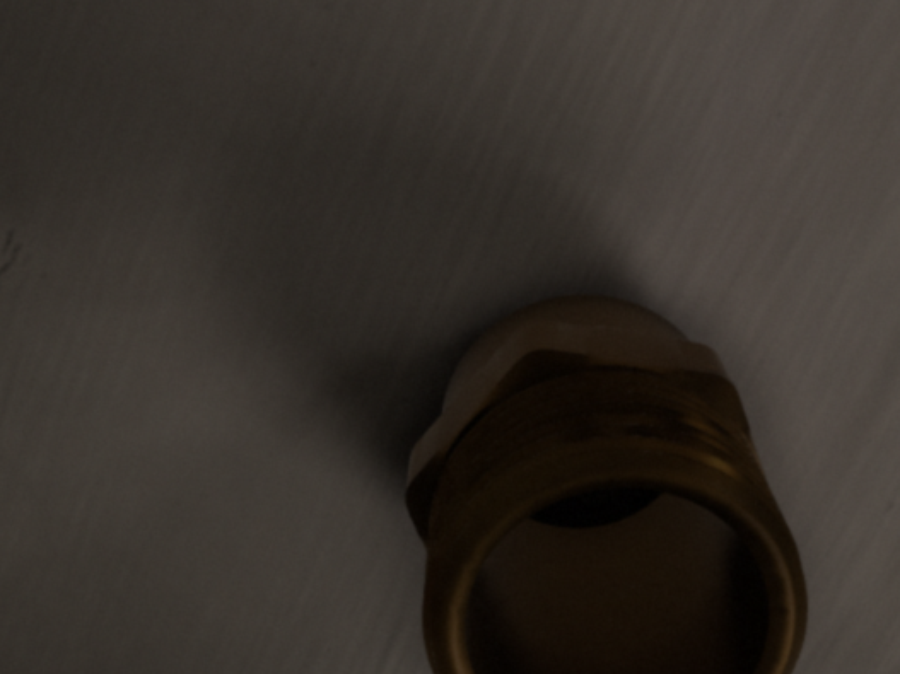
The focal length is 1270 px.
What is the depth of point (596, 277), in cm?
10.5
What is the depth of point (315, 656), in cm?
11.5
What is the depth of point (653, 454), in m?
0.076
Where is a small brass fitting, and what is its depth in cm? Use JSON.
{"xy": [680, 587], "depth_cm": 9.7}
